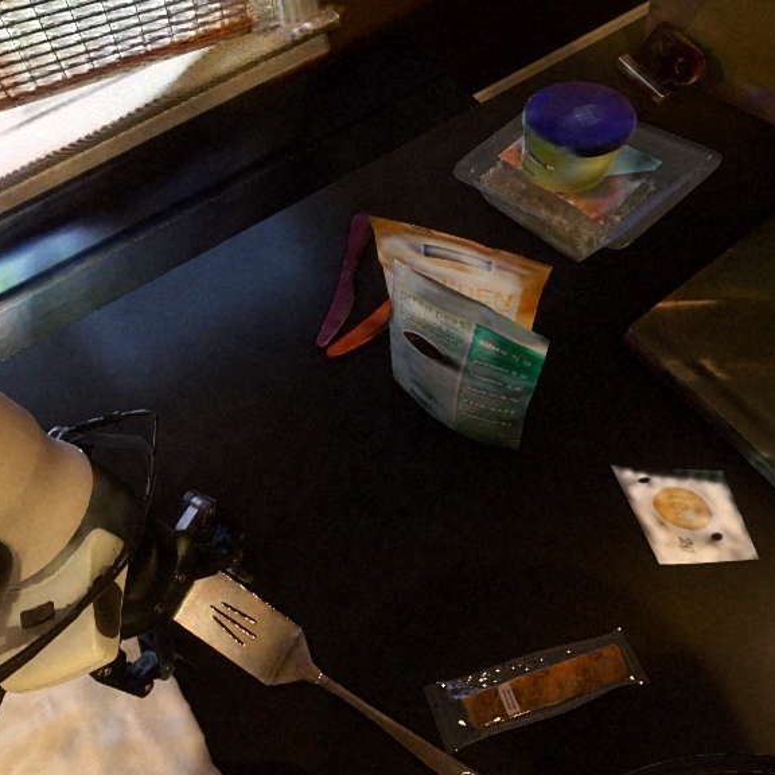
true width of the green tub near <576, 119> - 101 mm
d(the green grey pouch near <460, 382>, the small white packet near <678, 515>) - 225 mm
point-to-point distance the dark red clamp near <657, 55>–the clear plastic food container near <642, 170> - 203 mm
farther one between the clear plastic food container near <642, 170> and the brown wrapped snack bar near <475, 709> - The clear plastic food container
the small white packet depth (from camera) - 562 mm
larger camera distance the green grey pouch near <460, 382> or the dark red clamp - The dark red clamp
